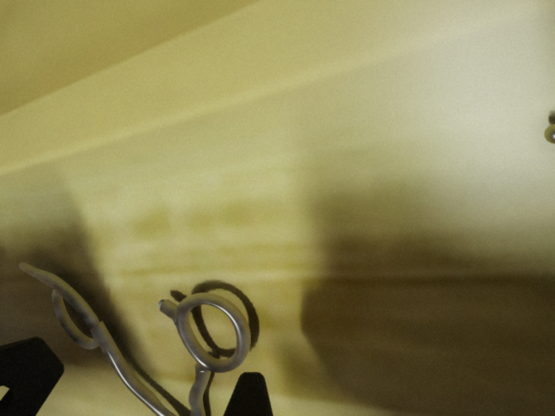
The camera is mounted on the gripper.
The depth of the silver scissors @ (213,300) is 12.7 cm.
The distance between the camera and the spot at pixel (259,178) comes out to 11.2 cm.
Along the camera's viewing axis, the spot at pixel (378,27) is 8.5 cm out.
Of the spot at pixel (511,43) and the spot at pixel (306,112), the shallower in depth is the spot at pixel (511,43).
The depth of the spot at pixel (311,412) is 13.7 cm.
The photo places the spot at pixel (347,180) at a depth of 10.0 cm.
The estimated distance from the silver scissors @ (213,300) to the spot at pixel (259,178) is 3.9 cm.
